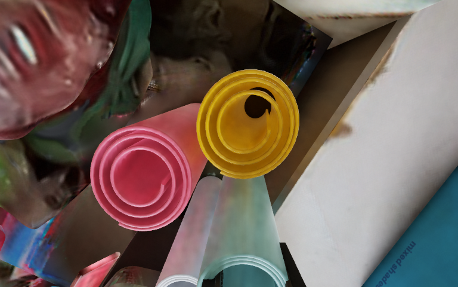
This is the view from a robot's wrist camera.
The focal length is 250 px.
[INFO] the yellow paper roll at column 225, row 125 physical width: 6.3 centimetres.
[INFO] Euclidean the yellow paper roll at column 225, row 125–the pink paper roll at column 136, row 174: 7.1 centimetres.
